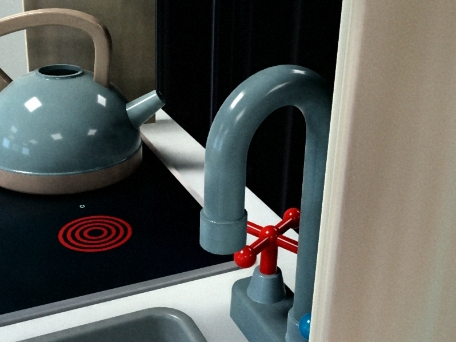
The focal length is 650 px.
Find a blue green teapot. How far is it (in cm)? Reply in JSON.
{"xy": [57, 112], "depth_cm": 49.3}
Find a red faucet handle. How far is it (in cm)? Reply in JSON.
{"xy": [271, 245], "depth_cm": 34.9}
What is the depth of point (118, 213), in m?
0.481
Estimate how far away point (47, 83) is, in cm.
50.7
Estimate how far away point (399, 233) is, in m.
0.171
